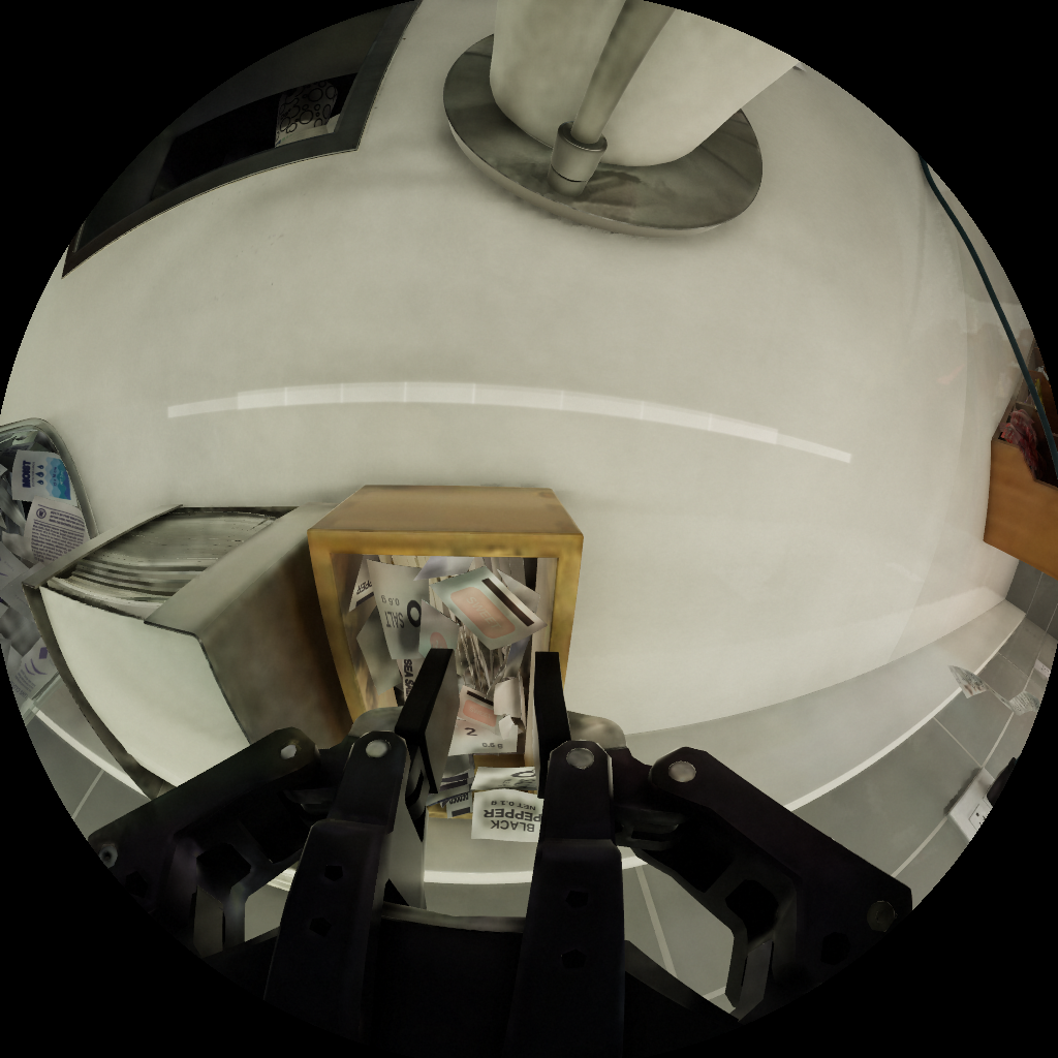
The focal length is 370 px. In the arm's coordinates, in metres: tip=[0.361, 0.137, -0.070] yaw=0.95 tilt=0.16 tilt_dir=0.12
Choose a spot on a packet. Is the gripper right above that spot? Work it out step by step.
Packet: at (472, 589)
Going straight down, the gripper lands at: (494, 636)
Gap right in the picture ≈ -0.005 m
Gap up in the picture ≈ 0.021 m
Picture right, in the arm's axes = (cos(yaw), sin(yaw)) = (cos(0.95), sin(0.95)) = (0.582, 0.813)
Picture up, in the arm's axes = (-sin(yaw), cos(yaw)) = (-0.813, 0.582)
Move = gap right × picture right + gap up × picture up = -0.005 × (0.582, 0.813) + 0.021 × (-0.813, 0.582) = (-0.020, 0.008) m
Goal = tip + move = (0.361, 0.137) + (-0.020, 0.008) = (0.341, 0.145) m
Length of the move = √((-0.020)² + 0.008²) = 0.022 m
Lined up (within 0.02 m)? 0.022 ≥ 0.02, so no
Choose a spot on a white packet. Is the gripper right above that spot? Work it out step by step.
White packet: at (474, 741)
Going straight down, the gripper lands at: (494, 636)
Gap right in the picture ≈ -0.011 m
Gap up in the picture ≈ -0.065 m
Picture right, in the arm's axes = (cos(yaw), sin(yaw)) = (cos(0.95), sin(0.95)) = (0.582, 0.813)
Picture up, in the arm's axes = (-sin(yaw), cos(yaw)) = (-0.813, 0.582)
Move = gap right × picture right + gap up × picture up = -0.011 × (0.582, 0.813) + (-0.065) × (-0.813, 0.582) = (0.046, -0.047) m
Goal = tip + move = (0.361, 0.137) + (0.046, -0.047) = (0.407, 0.090) m
Length of the move = √(0.046² + (-0.047)²) = 0.066 m
Lined up (within 0.02 m)? 0.066 ≥ 0.02, so no
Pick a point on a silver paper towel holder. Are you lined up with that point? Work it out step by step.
Silver paper towel holder: at (663, 198)
Going straight down, the gripper lands at: (494, 636)
Gap right in the picture ≈ 0.079 m
Gap up in the picture ≈ 0.178 m
Picture right, in the arm's axes = (cos(yaw), sin(yaw)) = (cos(0.95), sin(0.95)) = (0.582, 0.813)
Picture up, in the arm's axes = (-sin(yaw), cos(yaw)) = (-0.813, 0.582)
Move = gap right × picture right + gap up × picture up = 0.079 × (0.582, 0.813) + 0.178 × (-0.813, 0.582) = (-0.099, 0.168) m
Goal = tip + move = (0.361, 0.137) + (-0.099, 0.168) = (0.262, 0.305) m
Length of the move = √((-0.099)² + 0.168²) = 0.195 m
Lined up (within 0.02 m)? 0.195 ≥ 0.02, so no
